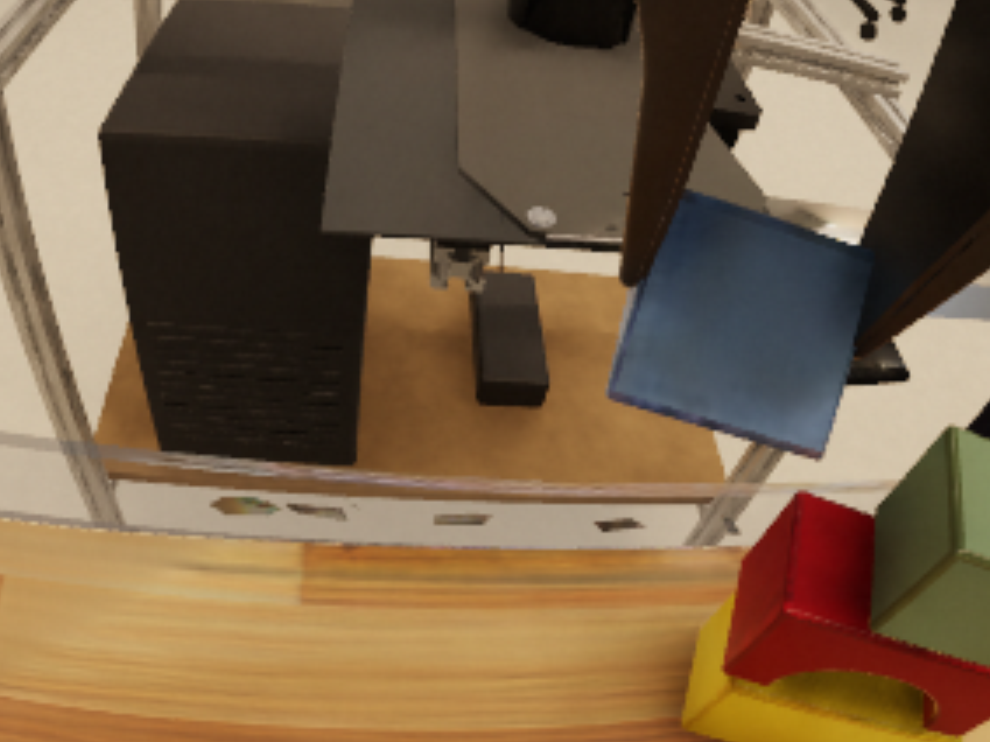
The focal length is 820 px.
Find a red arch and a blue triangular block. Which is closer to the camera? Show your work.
Red arch: at (788, 579), depth ≈ 13.8 cm
Blue triangular block: at (771, 327), depth ≈ 9.9 cm
Comparison: 9.9 < 13.8
Closer to the camera: blue triangular block
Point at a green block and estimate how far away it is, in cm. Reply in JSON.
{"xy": [981, 540], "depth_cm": 11.4}
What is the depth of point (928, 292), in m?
0.08
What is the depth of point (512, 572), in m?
0.19
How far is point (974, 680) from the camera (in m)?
0.13
